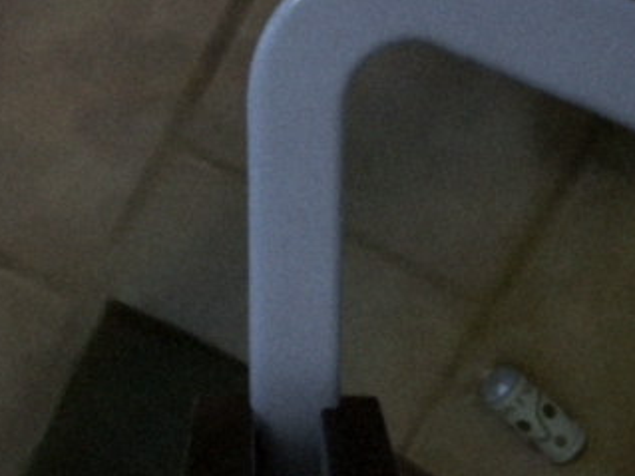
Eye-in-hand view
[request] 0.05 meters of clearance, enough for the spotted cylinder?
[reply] Yes
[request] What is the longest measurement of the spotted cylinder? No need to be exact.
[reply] 0.10 meters
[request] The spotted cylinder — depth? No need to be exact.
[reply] 0.95 meters
